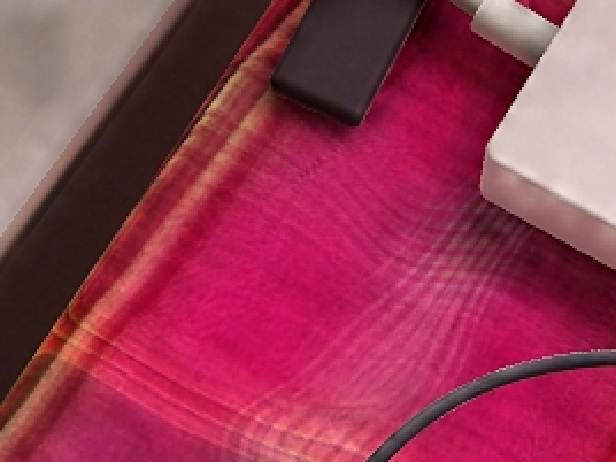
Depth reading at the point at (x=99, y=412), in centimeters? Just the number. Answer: 89.4
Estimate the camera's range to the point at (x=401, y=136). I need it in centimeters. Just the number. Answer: 92.2
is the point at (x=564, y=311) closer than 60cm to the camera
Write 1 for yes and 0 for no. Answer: 0
